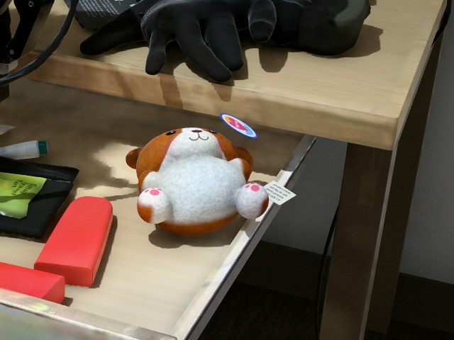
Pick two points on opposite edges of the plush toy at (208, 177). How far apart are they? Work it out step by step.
Actual size ≈ 8.4 cm
Edge pixels: (192, 127), (224, 226)
Apparent size = √((224 - 192)² + (226 - 127)²) = 104 px
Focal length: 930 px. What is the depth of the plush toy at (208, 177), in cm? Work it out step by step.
Distance from the camera = focal length × actual size / apparent size = 930 × 8.4 / 104 = 75.1 cm
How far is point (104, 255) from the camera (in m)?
0.699
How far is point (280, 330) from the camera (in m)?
1.728
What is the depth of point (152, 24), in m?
0.813
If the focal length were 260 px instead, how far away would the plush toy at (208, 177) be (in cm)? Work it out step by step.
Distance from the camera = focal length × actual size / apparent size = 260 × 8.4 / 104 = 21.0 cm
